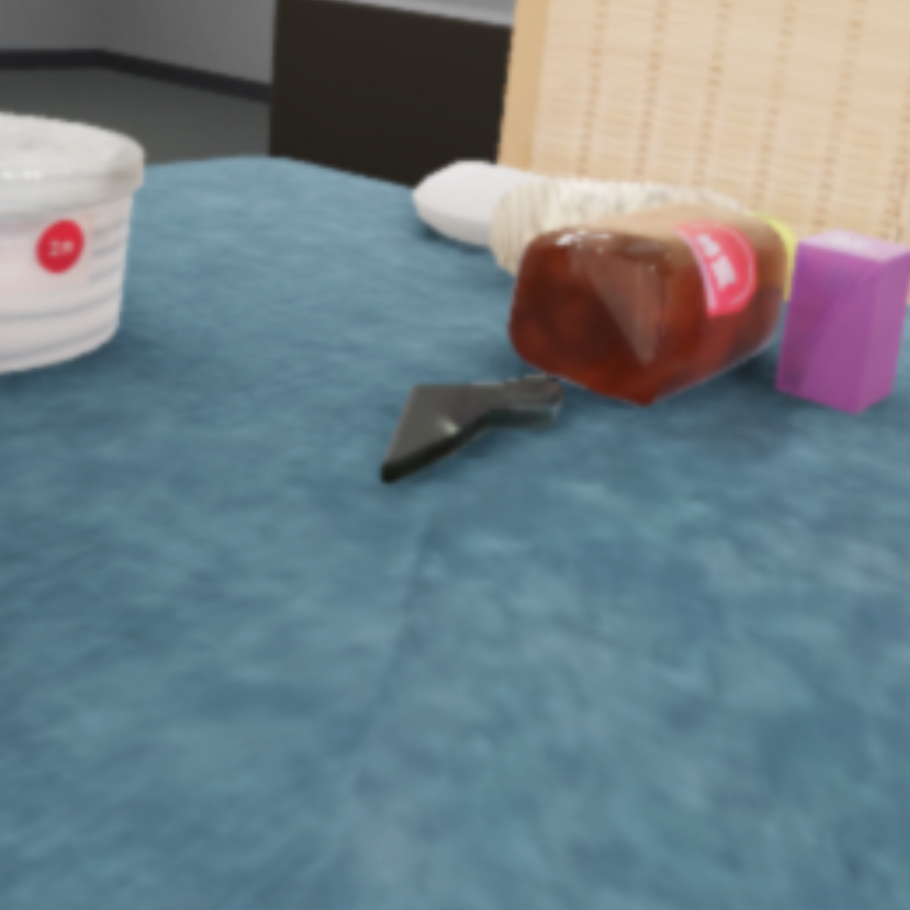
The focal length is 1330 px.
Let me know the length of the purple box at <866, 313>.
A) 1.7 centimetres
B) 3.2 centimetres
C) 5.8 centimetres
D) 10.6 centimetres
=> C
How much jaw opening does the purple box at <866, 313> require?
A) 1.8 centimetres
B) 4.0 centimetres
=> B
